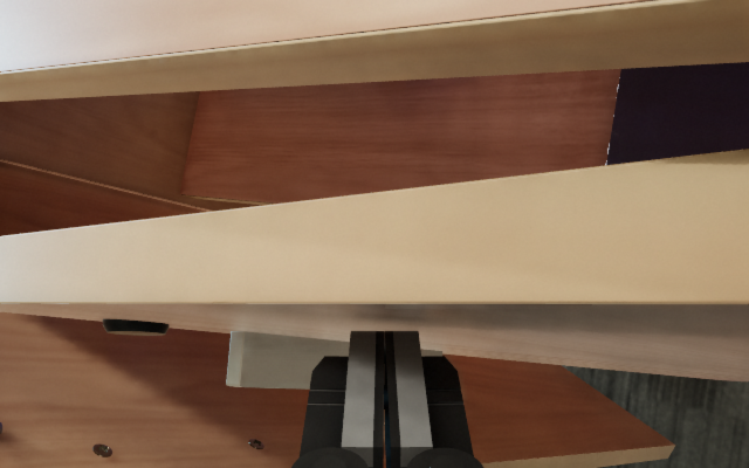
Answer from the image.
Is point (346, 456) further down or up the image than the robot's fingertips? Down.
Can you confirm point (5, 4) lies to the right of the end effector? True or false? False.
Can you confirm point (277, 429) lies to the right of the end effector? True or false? False.
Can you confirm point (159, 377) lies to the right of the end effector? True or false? False.
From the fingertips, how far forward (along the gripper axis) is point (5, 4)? 2.4in.
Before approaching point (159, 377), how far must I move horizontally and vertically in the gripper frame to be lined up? 5.0in left, then 7.0in down.
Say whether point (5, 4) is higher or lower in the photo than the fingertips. Higher.
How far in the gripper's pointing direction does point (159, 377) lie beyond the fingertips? 9.9in.
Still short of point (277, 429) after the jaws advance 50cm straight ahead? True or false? False.
